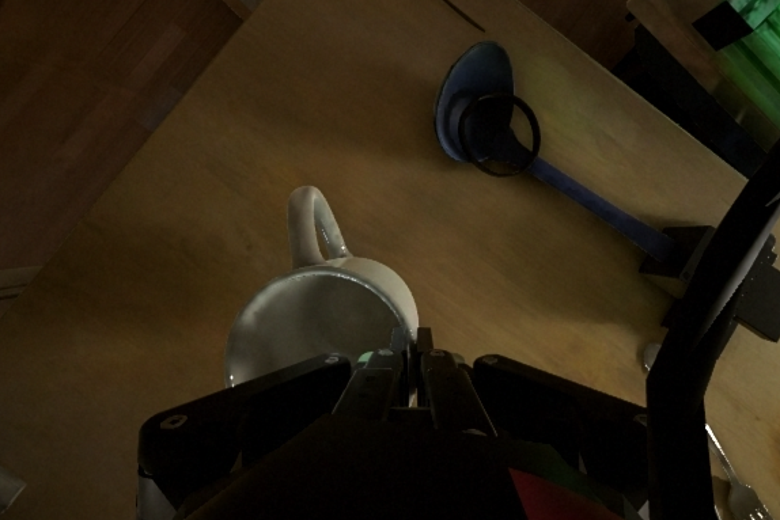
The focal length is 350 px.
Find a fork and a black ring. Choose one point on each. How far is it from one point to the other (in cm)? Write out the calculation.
Fork: at (742, 509), depth ≈ 29.0 cm
Black ring: at (481, 167), depth ≈ 26.2 cm
Difference across the image ≈ 35.6 cm
Depth difference = 29.0 - 26.2 = 2.8 cm
Distance = sqrt(difference across the image^2 + depth difference^2) = sqrt(35.6^2 + 2.8^2) = 35.7 cm
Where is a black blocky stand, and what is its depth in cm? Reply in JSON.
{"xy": [670, 247], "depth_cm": 27.0}
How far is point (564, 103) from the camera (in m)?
0.293
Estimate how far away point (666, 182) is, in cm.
29.8
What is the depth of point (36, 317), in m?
0.258
